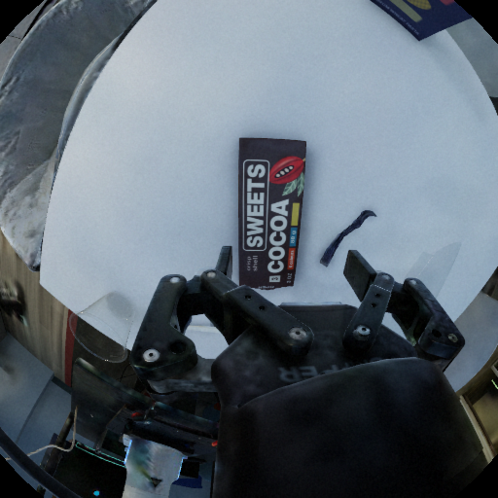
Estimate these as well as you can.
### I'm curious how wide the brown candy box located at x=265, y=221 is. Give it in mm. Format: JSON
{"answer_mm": 64}

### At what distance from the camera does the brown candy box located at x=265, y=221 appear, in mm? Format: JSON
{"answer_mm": 221}

